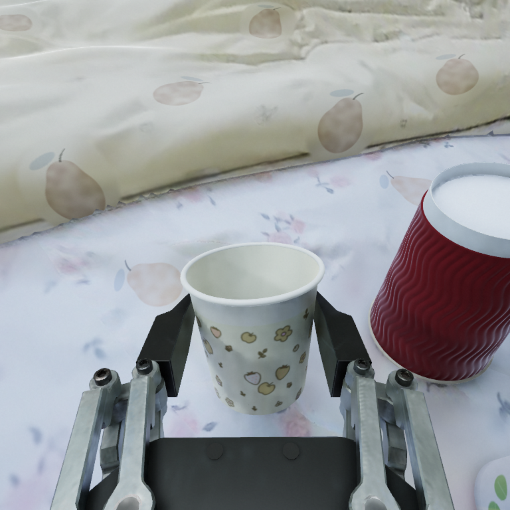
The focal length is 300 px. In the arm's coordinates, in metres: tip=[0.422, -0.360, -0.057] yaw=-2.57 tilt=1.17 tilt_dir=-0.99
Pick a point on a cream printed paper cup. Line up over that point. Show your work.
Cream printed paper cup: pixel (225, 289)
Spot straight below the gripper: (254, 312)
Gap right in the picture ≈ -0.017 m
Gap up in the picture ≈ 0.005 m
Picture right, in the arm's axes = (cos(yaw), sin(yaw)) = (cos(-2.57), sin(-2.57)) = (-0.841, -0.541)
Picture up, in the arm's axes = (-sin(yaw), cos(yaw)) = (0.541, -0.841)
Move = gap right × picture right + gap up × picture up = -0.017 × (-0.841, -0.541) + 0.005 × (0.541, -0.841) = (0.017, 0.005) m
New position = tip + move = (0.422, -0.360) + (0.017, 0.005) = (0.439, -0.355) m
Distance to move = √(0.017² + 0.005²) = 0.018 m
Already lined up (within 0.02 m)? 0.018 < 0.02, so yes
